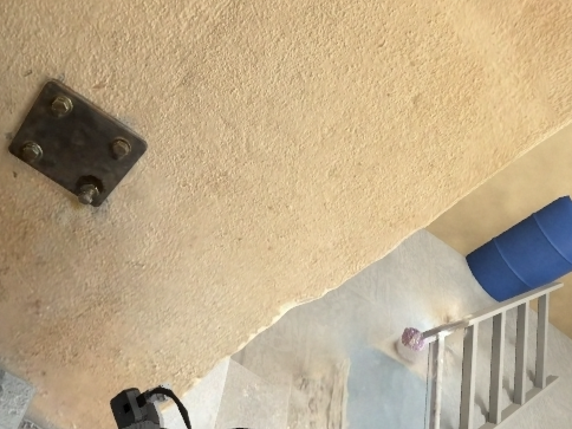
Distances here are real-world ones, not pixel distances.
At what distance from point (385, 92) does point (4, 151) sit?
0.411 metres

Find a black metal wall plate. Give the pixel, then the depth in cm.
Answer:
(64, 154), 62.9 cm

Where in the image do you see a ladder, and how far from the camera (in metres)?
(413, 339), 2.114 metres

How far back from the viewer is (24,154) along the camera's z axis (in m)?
0.633

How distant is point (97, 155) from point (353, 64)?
0.282 meters

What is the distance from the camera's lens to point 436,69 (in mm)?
541

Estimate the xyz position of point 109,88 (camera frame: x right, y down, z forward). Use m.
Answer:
(-0.173, -0.124, 0.581)

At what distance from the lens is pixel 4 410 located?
2.917 ft

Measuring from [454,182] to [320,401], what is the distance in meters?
1.685

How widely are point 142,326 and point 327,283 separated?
26.7 cm

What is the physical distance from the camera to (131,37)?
1.788ft

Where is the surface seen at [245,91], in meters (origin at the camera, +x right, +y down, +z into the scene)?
(-0.039, -0.117, 0.570)

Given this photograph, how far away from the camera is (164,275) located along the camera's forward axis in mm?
744

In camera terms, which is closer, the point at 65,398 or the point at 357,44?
the point at 357,44

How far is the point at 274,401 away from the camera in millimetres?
1692

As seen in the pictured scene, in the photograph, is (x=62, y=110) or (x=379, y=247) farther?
(x=379, y=247)

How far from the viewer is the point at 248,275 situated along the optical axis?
2.395 ft

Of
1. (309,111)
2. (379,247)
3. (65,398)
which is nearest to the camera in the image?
(309,111)

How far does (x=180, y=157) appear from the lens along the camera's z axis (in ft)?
2.055
